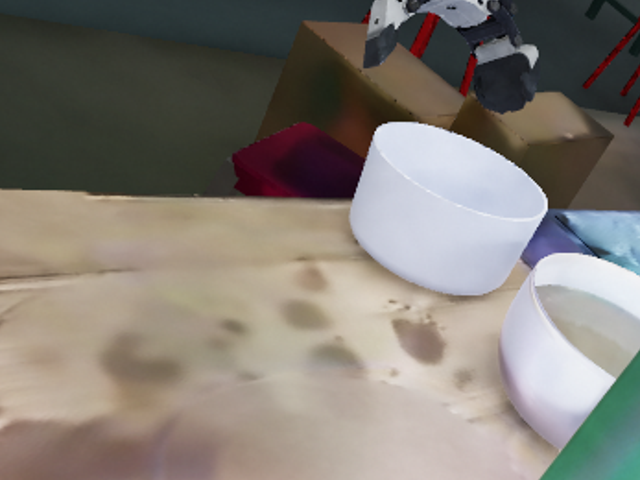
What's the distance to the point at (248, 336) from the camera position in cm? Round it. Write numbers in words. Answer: Fifty-six centimetres
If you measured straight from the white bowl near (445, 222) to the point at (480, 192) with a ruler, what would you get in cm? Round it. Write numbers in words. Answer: Fifteen centimetres
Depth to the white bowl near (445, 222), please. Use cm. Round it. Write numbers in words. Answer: Sixty-four centimetres
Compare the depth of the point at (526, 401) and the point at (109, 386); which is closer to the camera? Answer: The point at (109, 386)
